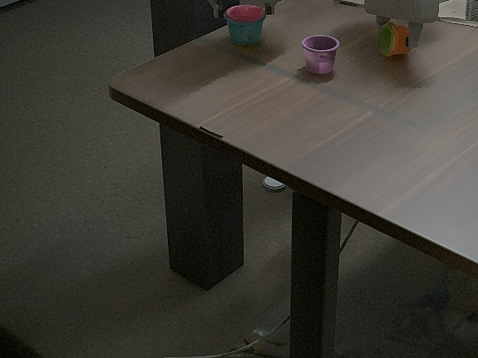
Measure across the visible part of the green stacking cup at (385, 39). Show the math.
Actual size ≈ 5.0 cm
Opposite edges: (385, 25), (385, 53)
Apparent size = 53 − 25 = 28 px
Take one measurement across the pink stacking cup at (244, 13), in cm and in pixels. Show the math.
Actual size ≈ 7.0 cm
Opposite edges: (225, 13), (265, 13)
Apparent size = 265 − 225 = 40 px
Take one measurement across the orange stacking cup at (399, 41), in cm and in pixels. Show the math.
Actual size ≈ 5.0 cm
Opposite edges: (399, 25), (399, 53)
Apparent size = 53 − 25 = 28 px
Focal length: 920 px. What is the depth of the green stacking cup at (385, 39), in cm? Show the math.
Depth = focal length × actual size ÷ apparent size = 920 × 5.0 ÷ 28 = 164.3 cm
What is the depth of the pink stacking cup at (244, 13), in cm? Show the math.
Depth = focal length × actual size ÷ apparent size = 920 × 7.0 ÷ 40 = 161.0 cm
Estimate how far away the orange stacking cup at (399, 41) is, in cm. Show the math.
Depth = focal length × actual size ÷ apparent size = 920 × 5.0 ÷ 28 = 164.3 cm
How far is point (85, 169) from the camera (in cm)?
283.5
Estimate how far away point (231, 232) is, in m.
2.369
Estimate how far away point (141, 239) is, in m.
2.554
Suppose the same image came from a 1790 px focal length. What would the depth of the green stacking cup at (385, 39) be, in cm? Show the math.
Depth = focal length × actual size ÷ apparent size = 1790 × 5.0 ÷ 28 = 319.6 cm
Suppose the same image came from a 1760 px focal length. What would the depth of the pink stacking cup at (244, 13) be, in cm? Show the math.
Depth = focal length × actual size ÷ apparent size = 1760 × 7.0 ÷ 40 = 308.0 cm
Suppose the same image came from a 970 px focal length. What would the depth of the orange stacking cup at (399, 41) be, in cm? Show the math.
Depth = focal length × actual size ÷ apparent size = 970 × 5.0 ÷ 28 = 173.2 cm
